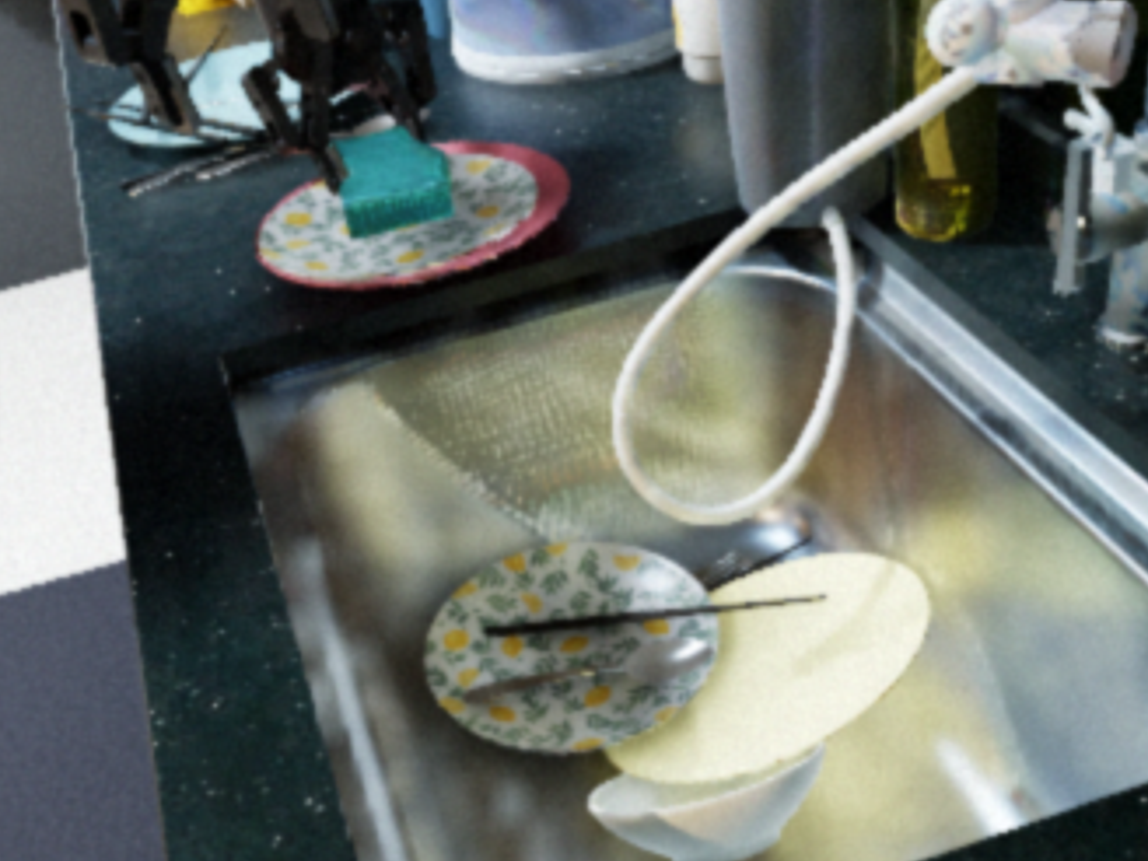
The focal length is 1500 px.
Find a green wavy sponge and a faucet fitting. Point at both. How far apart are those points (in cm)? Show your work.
Green wavy sponge: at (400, 187), depth ≈ 97.3 cm
Faucet fitting: at (1009, 40), depth ≈ 56.0 cm
Gap in the image plane ≈ 27.5 cm
Depth gap = 97.3 − 56.0 = 41.3 cm
Distance = √(gap in the image plane² + depth gap²) = √(27.5² + 41.3²) = 49.6 cm
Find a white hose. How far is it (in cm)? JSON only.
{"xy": [887, 138], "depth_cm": 72.7}
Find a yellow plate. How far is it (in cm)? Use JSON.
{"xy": [845, 638], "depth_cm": 95.3}
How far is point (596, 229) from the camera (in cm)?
103.4
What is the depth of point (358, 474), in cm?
102.6
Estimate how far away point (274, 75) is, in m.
1.017
